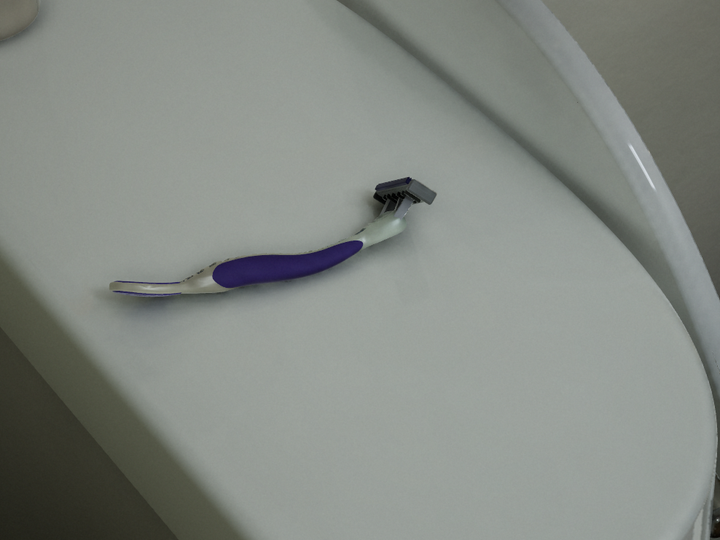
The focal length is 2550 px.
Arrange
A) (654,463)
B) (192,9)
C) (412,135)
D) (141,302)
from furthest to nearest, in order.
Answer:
(192,9) → (412,135) → (141,302) → (654,463)

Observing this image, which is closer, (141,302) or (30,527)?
(141,302)

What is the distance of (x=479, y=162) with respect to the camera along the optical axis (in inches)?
38.58

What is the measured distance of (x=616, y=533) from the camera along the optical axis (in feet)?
2.71

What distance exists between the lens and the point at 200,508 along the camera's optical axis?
85.1cm

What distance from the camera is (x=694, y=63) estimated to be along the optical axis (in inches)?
70.56

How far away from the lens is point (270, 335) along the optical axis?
896 mm

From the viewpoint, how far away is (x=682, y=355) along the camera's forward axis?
0.89 metres

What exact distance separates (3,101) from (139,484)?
193 millimetres

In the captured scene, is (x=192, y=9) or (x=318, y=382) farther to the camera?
(x=192, y=9)

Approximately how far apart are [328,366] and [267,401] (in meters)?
0.03

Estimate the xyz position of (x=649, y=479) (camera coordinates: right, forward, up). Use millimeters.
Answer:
(96, 845, -69)

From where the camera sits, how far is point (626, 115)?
0.94 metres

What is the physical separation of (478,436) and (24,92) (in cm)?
26.4

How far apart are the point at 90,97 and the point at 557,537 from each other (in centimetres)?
29.6

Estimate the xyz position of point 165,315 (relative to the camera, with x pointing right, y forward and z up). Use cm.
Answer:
(-6.9, 90.6, -1.6)

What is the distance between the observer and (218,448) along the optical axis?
2.800ft
